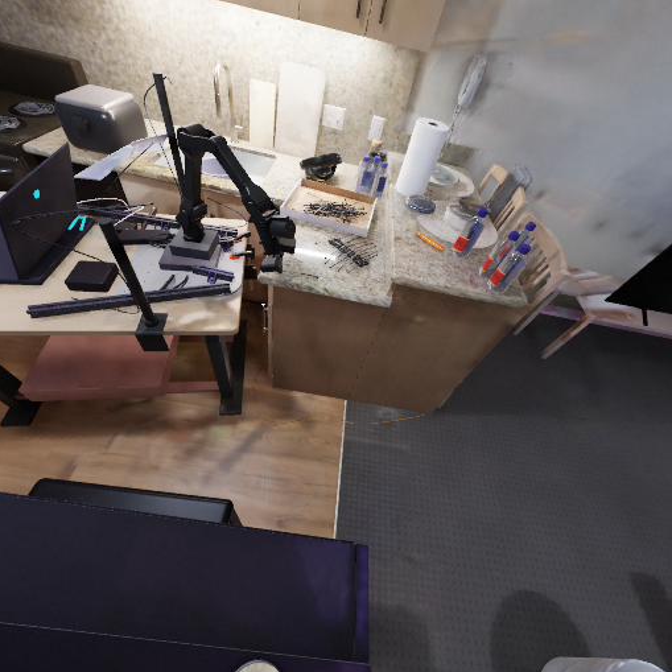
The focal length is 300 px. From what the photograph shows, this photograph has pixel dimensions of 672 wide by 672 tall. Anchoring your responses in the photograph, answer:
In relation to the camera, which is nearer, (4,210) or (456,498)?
(4,210)

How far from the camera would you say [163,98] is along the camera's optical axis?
1.016 meters

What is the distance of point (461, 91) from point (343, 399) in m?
1.750

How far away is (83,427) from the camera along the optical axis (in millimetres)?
1459

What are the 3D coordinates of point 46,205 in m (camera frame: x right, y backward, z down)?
(-0.978, -1.013, -0.441)

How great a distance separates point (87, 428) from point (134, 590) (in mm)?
1189

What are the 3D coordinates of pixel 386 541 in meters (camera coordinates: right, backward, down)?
(0.230, -1.369, 0.944)

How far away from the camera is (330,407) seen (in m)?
1.744

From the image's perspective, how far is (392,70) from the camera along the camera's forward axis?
1.509m

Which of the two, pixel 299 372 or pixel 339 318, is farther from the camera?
pixel 299 372

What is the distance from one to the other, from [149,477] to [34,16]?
232.1 cm

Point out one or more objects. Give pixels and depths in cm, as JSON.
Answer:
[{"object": "kitchen appliance", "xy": [93, 112], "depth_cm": 127.9}, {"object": "cutting board", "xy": [295, 114], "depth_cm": 165.3}]

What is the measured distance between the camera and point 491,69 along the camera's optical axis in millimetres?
1485

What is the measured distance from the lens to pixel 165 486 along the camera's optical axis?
53.58 inches

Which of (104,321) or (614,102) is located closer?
(104,321)

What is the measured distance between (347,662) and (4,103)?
273.6cm

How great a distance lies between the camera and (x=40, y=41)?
155.5 cm

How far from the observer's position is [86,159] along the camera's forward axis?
1.394 metres
